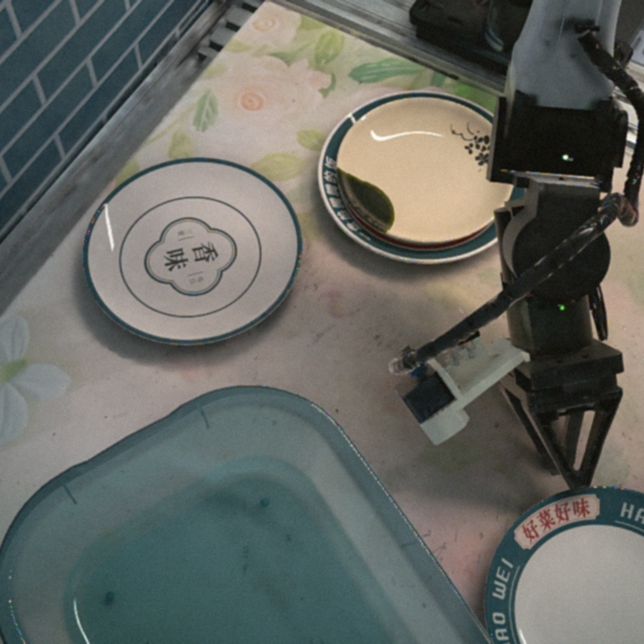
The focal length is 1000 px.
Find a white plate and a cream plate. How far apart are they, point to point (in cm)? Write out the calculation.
White plate: pixel (156, 239), depth: about 84.0 cm
Cream plate: pixel (425, 184), depth: about 86.2 cm
Offset across the image: about 23.3 cm
Depth offset = 86.2 - 84.0 = 2.2 cm
Distance = sqrt(offset across the image^2 + depth offset^2) = sqrt(23.3^2 + 2.2^2) = 23.4 cm
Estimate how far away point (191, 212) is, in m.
0.85
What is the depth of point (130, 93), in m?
0.98
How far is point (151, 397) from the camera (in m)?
0.78
